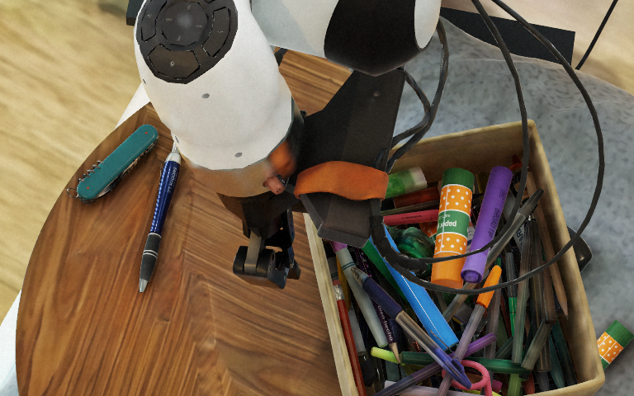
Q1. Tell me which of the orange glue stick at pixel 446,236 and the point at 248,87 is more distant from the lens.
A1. The orange glue stick at pixel 446,236.

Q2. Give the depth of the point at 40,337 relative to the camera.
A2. 1.70m.

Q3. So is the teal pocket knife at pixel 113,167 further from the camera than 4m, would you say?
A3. No.

